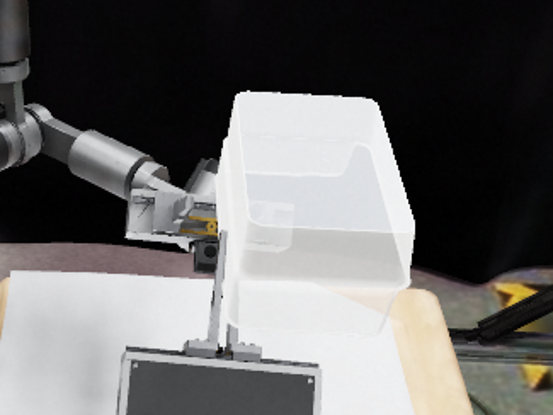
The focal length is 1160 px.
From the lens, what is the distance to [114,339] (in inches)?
57.15

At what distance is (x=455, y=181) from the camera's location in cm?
263.9

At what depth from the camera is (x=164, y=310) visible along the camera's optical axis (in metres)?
1.508

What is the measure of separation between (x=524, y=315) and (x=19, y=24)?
4.773 feet

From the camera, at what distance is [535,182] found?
8.741 feet

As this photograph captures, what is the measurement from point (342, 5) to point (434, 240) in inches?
24.05

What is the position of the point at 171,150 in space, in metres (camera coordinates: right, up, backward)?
(-0.239, 0.129, -2.612)

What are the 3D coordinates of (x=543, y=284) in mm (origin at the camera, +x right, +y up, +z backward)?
(613, -178, -2738)

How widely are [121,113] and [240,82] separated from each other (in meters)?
0.279

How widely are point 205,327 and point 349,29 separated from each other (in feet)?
3.745

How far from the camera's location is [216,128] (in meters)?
2.584

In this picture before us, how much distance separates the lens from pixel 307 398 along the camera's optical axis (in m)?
0.931

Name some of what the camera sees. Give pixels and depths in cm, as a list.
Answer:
- clear plastic bin (278, 186): 91.4 cm

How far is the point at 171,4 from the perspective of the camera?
2.477 meters

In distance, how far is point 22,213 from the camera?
2627 millimetres
